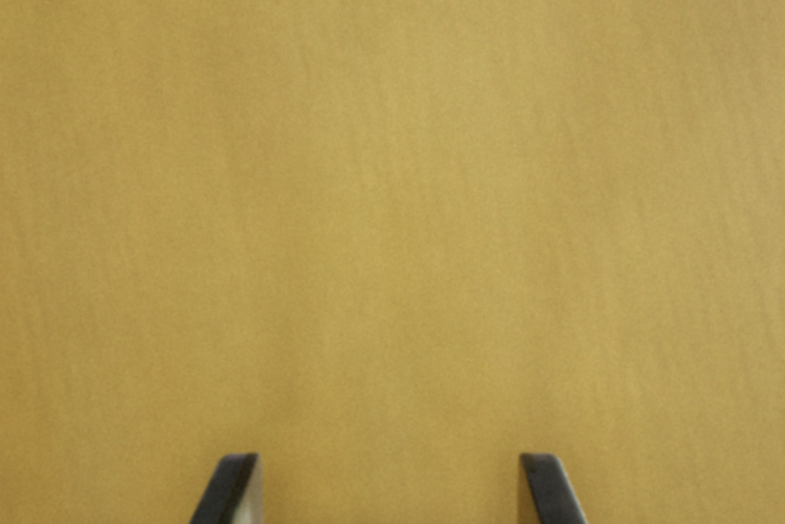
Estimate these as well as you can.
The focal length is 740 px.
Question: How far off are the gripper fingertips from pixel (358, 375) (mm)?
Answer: 23 mm

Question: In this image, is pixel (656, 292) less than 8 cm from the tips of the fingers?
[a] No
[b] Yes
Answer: [b] Yes

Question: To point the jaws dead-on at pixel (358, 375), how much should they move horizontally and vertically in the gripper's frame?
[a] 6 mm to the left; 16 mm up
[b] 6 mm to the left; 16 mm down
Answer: [a] 6 mm to the left; 16 mm up

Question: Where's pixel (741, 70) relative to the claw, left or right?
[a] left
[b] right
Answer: [b] right

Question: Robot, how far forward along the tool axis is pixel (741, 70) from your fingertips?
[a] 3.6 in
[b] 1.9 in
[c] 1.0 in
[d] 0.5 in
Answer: [c] 1.0 in

